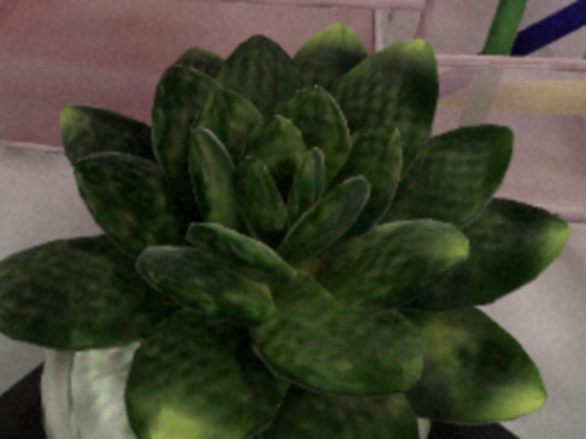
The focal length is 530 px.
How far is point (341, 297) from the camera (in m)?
0.061
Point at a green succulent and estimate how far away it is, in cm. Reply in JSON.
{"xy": [244, 316], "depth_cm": 5.6}
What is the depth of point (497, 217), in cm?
7.2
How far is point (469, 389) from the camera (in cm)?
6.0
